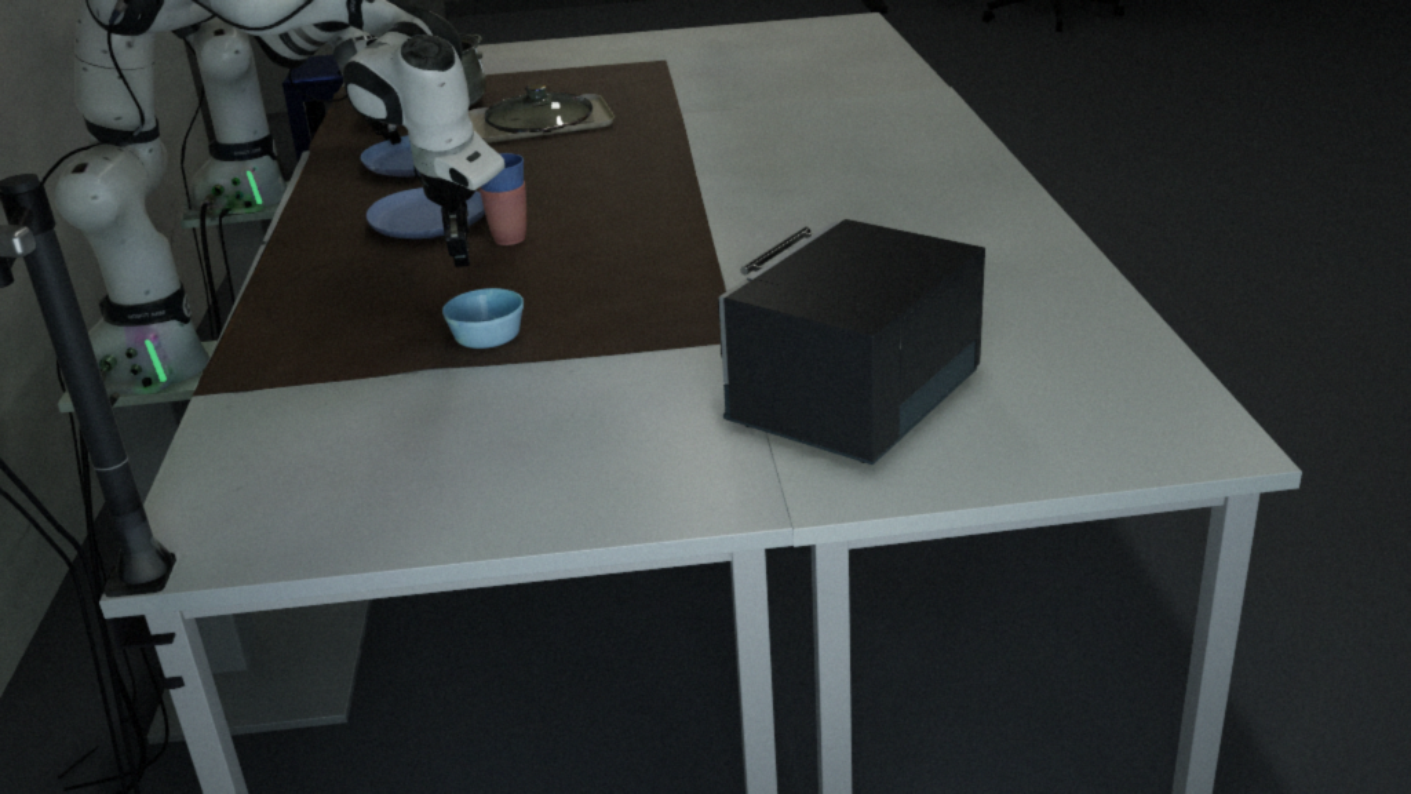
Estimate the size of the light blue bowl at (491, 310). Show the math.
Actual size ≈ 11.2 cm
Edge pixels: (443, 318), (520, 318)
Size in pixels = 520 − 443 = 77 px
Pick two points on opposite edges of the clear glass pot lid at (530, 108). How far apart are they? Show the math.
Actual size ≈ 22.8 cm
Edge pixels: (489, 108), (592, 108)
Size in pixels = 592 − 489 = 103 px
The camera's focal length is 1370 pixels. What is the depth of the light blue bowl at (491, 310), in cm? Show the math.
Distance = focal length × actual size ÷ size in pixels = 1370 × 11.2 ÷ 77 = 199.3 cm
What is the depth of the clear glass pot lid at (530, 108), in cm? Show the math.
Distance = focal length × actual size ÷ size in pixels = 1370 × 22.8 ÷ 103 = 303.3 cm
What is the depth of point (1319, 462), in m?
2.980
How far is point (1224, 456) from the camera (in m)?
1.657
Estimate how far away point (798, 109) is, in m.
2.961
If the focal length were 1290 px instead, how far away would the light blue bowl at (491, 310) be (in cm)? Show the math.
Distance = focal length × actual size ÷ size in pixels = 1290 × 11.2 ÷ 77 = 187.6 cm
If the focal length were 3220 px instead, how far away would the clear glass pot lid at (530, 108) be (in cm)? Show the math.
Distance = focal length × actual size ÷ size in pixels = 3220 × 22.8 ÷ 103 = 712.8 cm
